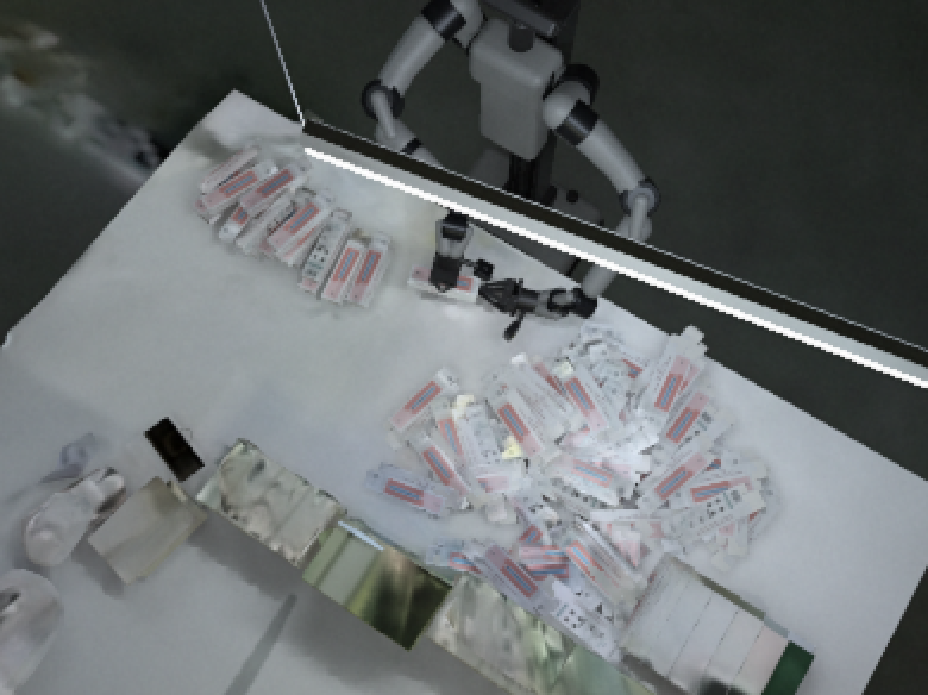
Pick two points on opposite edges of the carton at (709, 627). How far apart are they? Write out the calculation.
Physical size ≈ 25.6 cm
Endpoints: (678, 687), (730, 590)
Apparent size = √((730 − 678)² + (687 − 590)²) = 110 px
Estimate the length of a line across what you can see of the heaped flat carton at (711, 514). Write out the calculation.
Physical size ≈ 24.8 cm
Endpoints: (666, 537), (758, 491)
Apparent size = √((758 − 666)² + (537 − 491)²) = 103 px
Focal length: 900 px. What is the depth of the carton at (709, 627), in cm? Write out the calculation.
Depth = focal length × physical size / apparent size = 900 × 25.6 / 110 = 209.5 cm
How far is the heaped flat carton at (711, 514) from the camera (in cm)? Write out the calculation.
Depth = focal length × physical size / apparent size = 900 × 24.8 / 103 = 216.7 cm
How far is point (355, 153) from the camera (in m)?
1.244
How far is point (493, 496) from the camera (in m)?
2.192
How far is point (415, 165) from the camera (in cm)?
123.9
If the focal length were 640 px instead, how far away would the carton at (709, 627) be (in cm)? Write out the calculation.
Depth = focal length × physical size / apparent size = 640 × 25.6 / 110 = 148.9 cm
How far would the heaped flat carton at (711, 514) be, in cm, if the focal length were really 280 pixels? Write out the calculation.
Depth = focal length × physical size / apparent size = 280 × 24.8 / 103 = 67.4 cm
